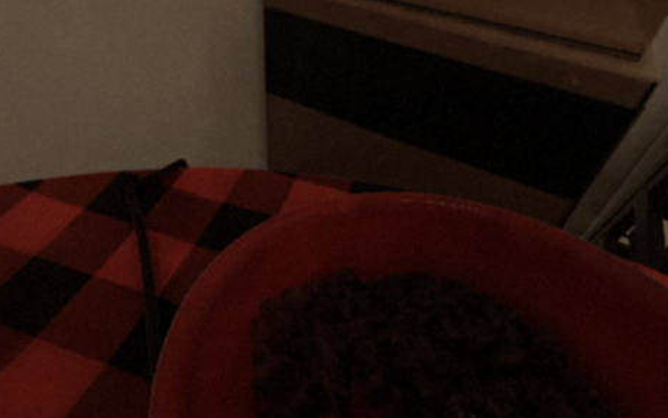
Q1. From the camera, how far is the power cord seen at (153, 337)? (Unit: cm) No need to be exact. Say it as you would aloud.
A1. nineteen centimetres

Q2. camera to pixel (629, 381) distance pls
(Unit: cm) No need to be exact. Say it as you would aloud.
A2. thirteen centimetres

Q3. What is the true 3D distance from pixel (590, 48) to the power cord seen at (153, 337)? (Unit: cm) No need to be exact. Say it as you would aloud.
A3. fifty-eight centimetres

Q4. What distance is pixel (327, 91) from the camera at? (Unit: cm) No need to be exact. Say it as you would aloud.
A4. sixty-eight centimetres

